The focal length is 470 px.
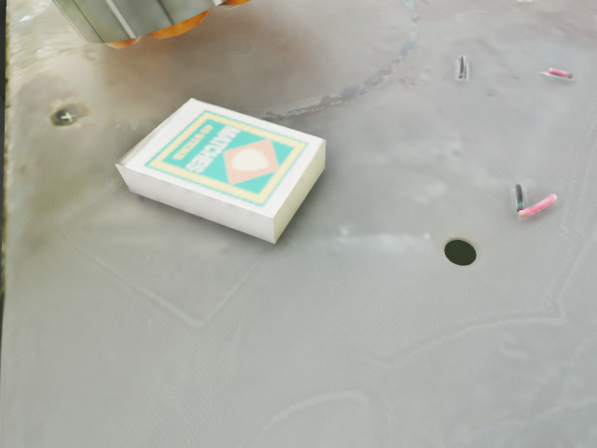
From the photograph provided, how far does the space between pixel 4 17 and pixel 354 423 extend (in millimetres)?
400

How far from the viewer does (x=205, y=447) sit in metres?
0.102

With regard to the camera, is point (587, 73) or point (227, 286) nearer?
point (227, 286)

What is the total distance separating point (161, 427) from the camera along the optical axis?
0.344 ft

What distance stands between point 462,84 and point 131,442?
0.523 ft

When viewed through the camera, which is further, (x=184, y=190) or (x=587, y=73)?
(x=587, y=73)

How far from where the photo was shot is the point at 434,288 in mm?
124

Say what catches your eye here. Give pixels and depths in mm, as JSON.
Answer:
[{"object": "matchbox", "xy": [262, 188], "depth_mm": 130}, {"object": "pink wire clipping", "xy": [529, 211], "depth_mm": 136}]

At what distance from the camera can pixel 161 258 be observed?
0.132 metres

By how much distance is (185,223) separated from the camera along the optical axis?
0.140m

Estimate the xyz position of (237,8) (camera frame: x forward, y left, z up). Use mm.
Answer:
(215, 28, 99)

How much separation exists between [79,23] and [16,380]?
0.378 feet

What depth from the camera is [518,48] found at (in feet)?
0.624

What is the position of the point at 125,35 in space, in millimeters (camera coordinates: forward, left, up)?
(150, 56, 61)

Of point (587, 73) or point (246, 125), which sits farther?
point (587, 73)

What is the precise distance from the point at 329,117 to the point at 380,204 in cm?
4.3

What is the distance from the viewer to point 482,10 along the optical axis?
0.683ft

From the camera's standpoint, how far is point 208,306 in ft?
0.403
